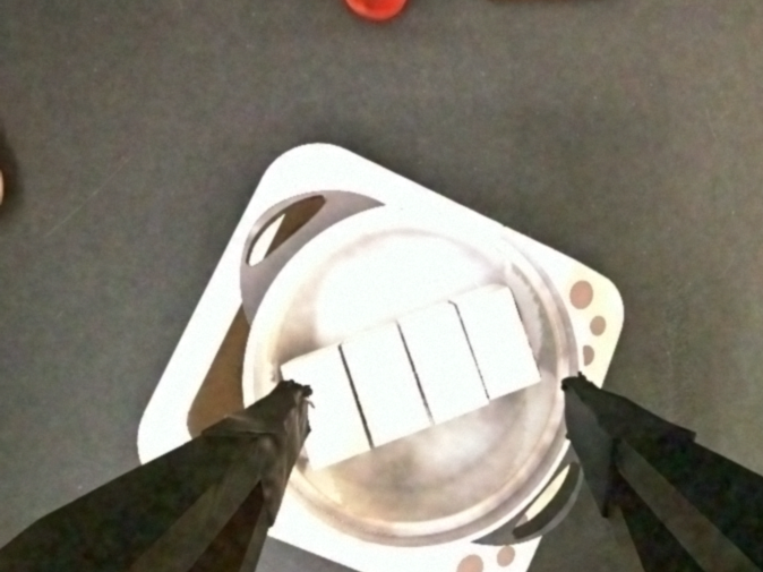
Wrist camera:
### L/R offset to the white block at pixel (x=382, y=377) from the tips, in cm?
From here, 1.9 cm to the left.

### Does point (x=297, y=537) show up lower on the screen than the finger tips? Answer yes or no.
Yes.

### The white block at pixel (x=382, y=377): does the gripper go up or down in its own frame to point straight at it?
Shift down.

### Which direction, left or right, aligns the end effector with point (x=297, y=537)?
Left for point (x=297, y=537).

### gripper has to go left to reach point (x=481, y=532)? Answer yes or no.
no

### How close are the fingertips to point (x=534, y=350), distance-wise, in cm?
About 9.5 cm from point (x=534, y=350).

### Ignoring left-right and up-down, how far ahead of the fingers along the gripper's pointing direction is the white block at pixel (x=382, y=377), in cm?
4.3 cm more.

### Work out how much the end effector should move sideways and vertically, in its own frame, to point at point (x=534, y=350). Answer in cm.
Shift 4.0 cm to the right and 4.3 cm down.

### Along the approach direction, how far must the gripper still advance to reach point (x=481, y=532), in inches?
Still 0.5 in.

